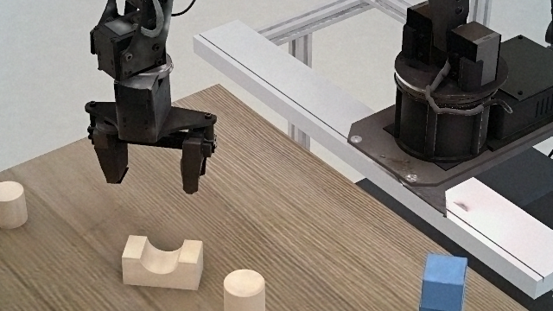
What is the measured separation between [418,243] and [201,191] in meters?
0.201

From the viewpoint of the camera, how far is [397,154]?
1.174 metres

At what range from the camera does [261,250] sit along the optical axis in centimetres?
106.7

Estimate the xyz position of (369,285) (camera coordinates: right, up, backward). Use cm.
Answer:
(7.6, -10.6, -103.2)

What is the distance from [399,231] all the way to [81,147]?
31.5 centimetres

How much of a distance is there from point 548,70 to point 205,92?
1.106 feet

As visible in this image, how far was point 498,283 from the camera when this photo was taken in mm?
1577

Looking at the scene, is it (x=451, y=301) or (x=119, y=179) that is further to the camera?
(x=119, y=179)

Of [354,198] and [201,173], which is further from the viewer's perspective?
[354,198]

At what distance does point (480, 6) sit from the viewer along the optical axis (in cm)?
162.2

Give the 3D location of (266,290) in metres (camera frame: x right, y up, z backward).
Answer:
(-0.008, -0.110, -1.026)

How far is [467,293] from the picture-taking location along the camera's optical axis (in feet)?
3.360

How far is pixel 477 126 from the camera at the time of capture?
1.147 meters

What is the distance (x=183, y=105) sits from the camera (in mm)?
1247

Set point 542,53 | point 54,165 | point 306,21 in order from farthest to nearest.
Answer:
point 306,21 > point 542,53 > point 54,165

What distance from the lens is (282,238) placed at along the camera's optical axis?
1081 mm

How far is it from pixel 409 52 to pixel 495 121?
0.104 metres

